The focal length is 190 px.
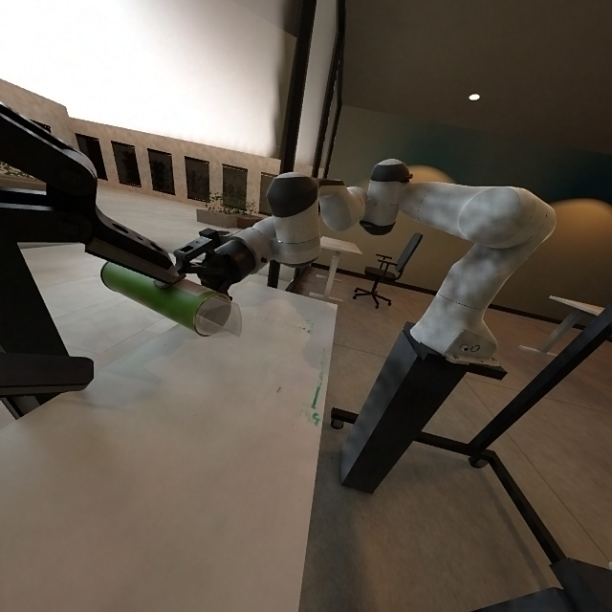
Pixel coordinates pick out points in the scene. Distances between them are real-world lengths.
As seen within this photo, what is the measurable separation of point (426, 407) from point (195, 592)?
63.6cm

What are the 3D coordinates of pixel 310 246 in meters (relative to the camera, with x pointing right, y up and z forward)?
(0.009, 0.125, 0.393)

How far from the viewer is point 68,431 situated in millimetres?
247

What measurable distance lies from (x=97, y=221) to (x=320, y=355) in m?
0.451

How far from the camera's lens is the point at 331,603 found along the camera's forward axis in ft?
1.907

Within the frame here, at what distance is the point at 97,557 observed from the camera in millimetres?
171

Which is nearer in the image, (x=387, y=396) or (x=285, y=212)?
(x=285, y=212)

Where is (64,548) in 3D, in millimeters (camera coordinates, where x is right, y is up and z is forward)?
(-222, -223, 172)

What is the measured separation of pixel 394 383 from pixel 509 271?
41.2cm

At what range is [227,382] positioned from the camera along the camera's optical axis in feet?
1.172

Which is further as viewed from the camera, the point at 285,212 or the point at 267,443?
the point at 285,212

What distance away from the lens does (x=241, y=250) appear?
361 millimetres

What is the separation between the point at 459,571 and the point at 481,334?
0.938 meters

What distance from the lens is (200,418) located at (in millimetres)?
293

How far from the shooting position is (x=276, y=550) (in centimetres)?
19.4

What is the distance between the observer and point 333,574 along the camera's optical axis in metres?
0.630

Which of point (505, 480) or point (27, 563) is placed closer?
point (27, 563)

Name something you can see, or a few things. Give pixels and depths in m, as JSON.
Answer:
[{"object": "clear container", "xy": [229, 318], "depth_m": 0.281}, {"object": "green chips container", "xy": [177, 296], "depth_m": 0.262}]
